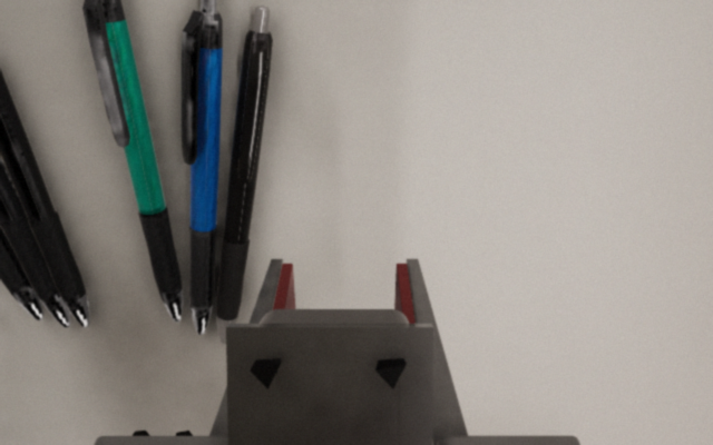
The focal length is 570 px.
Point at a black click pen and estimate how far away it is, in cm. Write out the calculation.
Location: (250, 124)
Opposite edges: (230, 161), (259, 164)
Size in the image = sqrt((259 - 230)**2 + (164 - 161)**2) = 29 px
Physical size ~ 1.0 cm
Distance = focal length * physical size / size in the image = 570 * 1.0 / 29 = 19.7 cm
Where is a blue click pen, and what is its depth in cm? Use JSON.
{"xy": [206, 82], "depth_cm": 19.5}
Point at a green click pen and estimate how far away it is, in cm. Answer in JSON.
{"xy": [113, 51], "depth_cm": 19.0}
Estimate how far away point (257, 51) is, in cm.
18.7
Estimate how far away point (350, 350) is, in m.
0.07
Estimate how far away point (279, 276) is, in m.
0.16
